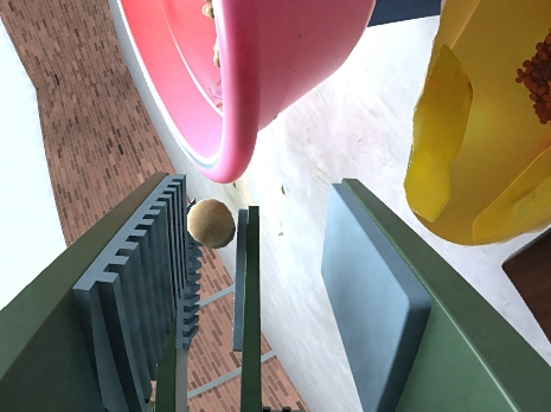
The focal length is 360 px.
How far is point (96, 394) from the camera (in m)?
0.04
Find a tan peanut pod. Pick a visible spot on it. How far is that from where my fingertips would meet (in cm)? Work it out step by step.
Where the fingertips would meet: at (254, 228), depth ≈ 8.1 cm
Tan peanut pod: at (204, 219), depth ≈ 9.6 cm
Forward = object depth - fingertip depth = 9.6 - 8.1 = 1.5 cm
Right of the fingertips ≈ -1.4 cm
Down from the fingertips ≈ 0.0 cm
Total distance = √(forward² + right² + down²) = √(1.5² + (-1.4)² + 0.0²) = 2.1 cm
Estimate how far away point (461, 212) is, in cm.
33.6
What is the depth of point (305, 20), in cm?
18.6
